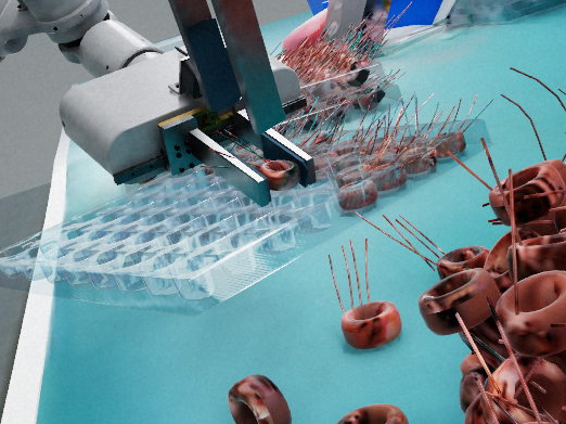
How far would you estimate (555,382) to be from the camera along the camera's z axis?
0.274 metres

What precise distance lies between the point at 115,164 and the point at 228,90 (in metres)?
0.138

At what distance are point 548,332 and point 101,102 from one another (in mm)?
503

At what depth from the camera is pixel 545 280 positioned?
278mm

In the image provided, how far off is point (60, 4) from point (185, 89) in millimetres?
186

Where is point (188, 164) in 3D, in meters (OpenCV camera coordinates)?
(-0.068, -0.034, 0.696)

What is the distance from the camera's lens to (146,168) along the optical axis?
2.264 ft

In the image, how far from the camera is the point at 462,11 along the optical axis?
1410mm

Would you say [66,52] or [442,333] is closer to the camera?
[442,333]

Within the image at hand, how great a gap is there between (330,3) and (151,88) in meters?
0.699

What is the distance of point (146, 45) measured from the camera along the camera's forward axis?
78.1cm

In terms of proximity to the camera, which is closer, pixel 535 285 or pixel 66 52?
pixel 535 285

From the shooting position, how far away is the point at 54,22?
824 mm

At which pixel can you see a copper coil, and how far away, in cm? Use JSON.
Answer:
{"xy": [286, 174], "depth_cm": 62.6}

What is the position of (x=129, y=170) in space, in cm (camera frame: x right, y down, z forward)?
(-10.8, -2.9, 68.3)

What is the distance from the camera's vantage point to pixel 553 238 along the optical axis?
31.1 centimetres

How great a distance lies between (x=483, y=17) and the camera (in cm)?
135.1

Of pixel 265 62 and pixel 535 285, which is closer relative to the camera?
pixel 535 285
